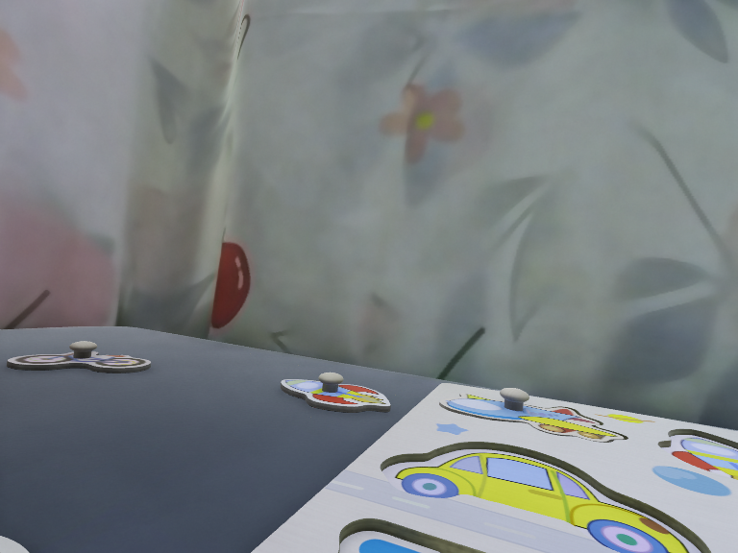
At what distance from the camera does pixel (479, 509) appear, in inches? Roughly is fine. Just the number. 4
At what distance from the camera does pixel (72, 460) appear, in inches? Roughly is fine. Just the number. 4
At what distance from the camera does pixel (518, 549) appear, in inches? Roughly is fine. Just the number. 3
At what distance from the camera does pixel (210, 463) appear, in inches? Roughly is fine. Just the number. 5
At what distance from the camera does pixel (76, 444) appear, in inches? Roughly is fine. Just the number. 5
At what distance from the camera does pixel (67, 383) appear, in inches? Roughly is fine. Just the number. 7
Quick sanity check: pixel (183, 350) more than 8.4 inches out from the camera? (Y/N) Y
